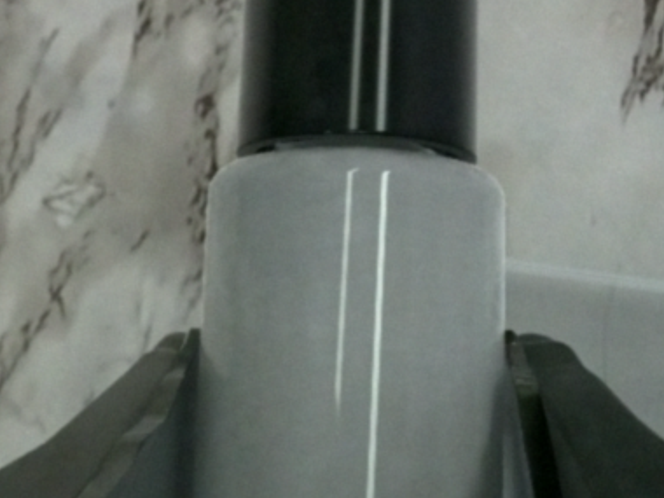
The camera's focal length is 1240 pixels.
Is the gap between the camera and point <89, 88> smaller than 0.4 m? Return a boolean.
true

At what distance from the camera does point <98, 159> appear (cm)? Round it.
~25 cm

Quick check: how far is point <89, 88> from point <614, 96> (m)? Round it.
~0.11 m

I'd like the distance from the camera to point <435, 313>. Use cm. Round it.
~13 cm

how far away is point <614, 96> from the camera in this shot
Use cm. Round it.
~26 cm

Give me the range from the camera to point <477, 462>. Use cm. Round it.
~13 cm

